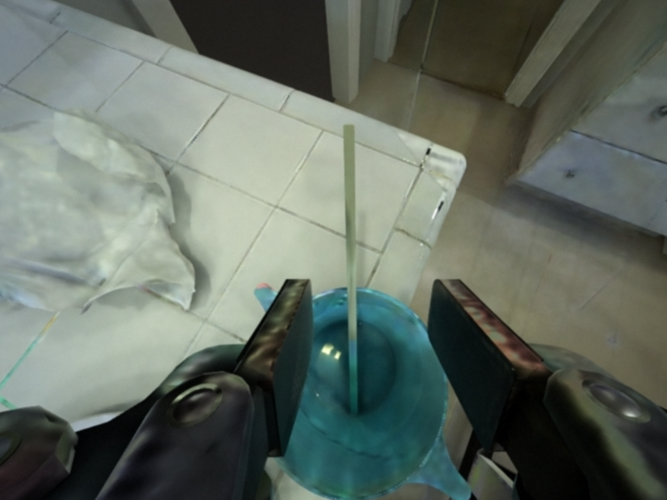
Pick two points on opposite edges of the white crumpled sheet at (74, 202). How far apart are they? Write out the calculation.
True size: about 14.7 cm
Edges: (74, 108), (74, 307)
Size in the image = 307 - 108 = 199 px
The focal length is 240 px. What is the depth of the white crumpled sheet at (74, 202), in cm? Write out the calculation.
Depth = focal length * true size / size in the image = 240 * 14.7 / 199 = 17.7 cm
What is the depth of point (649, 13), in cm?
73.1
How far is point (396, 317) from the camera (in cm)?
14.4
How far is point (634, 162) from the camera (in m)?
0.878
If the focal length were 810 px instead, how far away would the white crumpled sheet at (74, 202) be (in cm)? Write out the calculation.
Depth = focal length * true size / size in the image = 810 * 14.7 / 199 = 59.8 cm
